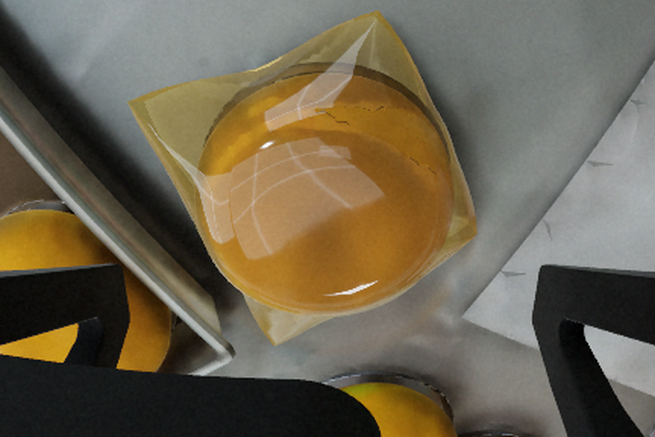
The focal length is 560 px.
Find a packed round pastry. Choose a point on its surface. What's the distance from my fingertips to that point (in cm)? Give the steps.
Where the fingertips would meet: at (330, 298), depth ≈ 11.4 cm
Packed round pastry: at (335, 219), depth ≈ 15.5 cm
Ahead = object depth - fingertip depth = 15.5 - 11.4 = 4.1 cm
Right of the fingertips ≈ 0.1 cm
Down from the fingertips ≈ -1.3 cm
Distance = sqrt(ahead^2 + right^2 + down^2) = sqrt(4.1^2 + 0.1^2 + (-1.3)^2) = 4.3 cm
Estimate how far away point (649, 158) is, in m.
0.182
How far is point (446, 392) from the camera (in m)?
0.244
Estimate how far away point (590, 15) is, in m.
0.166
